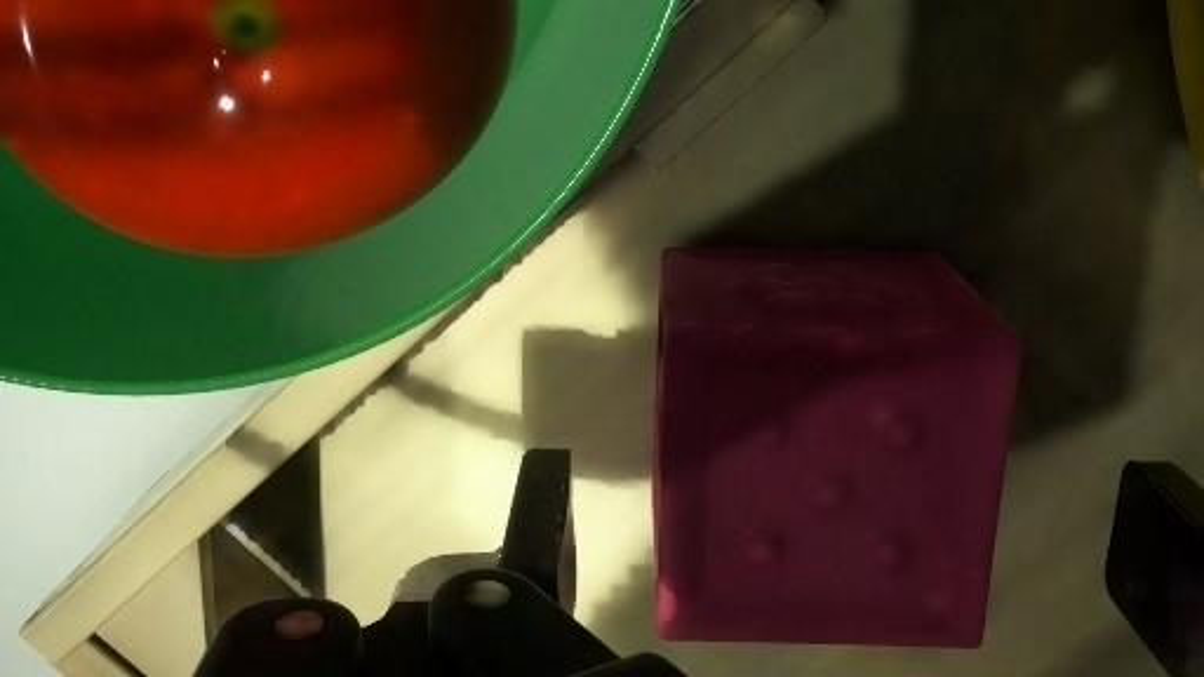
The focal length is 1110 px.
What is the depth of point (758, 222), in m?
0.21
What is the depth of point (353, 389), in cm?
17.3
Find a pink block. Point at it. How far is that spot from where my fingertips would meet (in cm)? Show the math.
Where the fingertips would meet: pixel (828, 480), depth ≈ 17.0 cm
Pink block: pixel (883, 377), depth ≈ 17.1 cm
Forward = object depth − fingertip depth = 17.1 − 17.0 = 0.1 cm
Right of the fingertips ≈ 0.9 cm
Down from the fingertips ≈ -1.6 cm
Straight-line distance = √(forward² + right² + down²) = √(0.1² + 0.9² + (-1.6)²) = 1.8 cm
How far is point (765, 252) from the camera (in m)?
0.21
